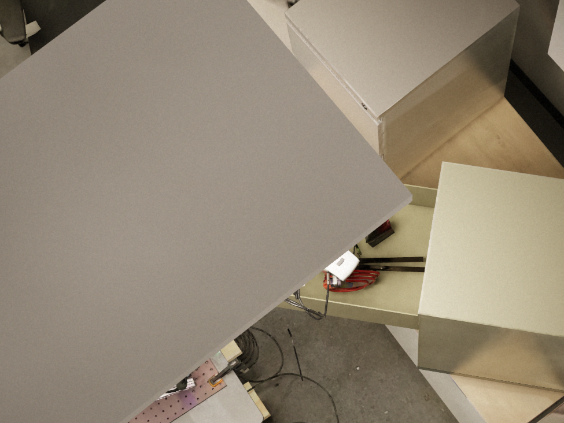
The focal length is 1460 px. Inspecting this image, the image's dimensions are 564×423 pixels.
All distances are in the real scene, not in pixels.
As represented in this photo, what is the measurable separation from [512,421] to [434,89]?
3.261 feet

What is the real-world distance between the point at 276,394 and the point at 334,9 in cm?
177.2

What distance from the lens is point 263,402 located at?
200.71 inches

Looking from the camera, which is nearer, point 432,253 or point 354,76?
point 432,253

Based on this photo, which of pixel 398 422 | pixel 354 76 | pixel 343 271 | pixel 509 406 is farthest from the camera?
pixel 398 422

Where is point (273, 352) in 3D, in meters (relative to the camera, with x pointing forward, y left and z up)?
(5.142, 0.030, -0.497)

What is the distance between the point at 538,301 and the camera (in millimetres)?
3435

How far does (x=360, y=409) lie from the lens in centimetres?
506.2

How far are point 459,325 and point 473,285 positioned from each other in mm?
107

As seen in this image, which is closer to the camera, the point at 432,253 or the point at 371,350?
the point at 432,253

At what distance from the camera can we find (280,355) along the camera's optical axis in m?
5.137

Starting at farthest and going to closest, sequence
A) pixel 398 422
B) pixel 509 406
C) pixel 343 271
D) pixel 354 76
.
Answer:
pixel 398 422 > pixel 509 406 > pixel 354 76 > pixel 343 271

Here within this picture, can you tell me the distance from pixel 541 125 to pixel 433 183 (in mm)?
1091

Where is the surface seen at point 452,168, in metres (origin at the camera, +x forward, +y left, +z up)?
(3.538, -0.411, 0.104)

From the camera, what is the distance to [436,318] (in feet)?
11.338

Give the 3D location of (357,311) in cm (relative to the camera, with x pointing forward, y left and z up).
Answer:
(368.2, -19.1, -25.3)

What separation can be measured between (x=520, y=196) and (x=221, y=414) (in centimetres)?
117.3

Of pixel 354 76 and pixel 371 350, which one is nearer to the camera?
pixel 354 76

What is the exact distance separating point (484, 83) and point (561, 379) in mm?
851

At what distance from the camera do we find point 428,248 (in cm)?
348.9

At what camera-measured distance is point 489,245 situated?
136.99 inches

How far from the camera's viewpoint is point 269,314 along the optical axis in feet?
16.993

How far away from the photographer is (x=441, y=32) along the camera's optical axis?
372.9cm
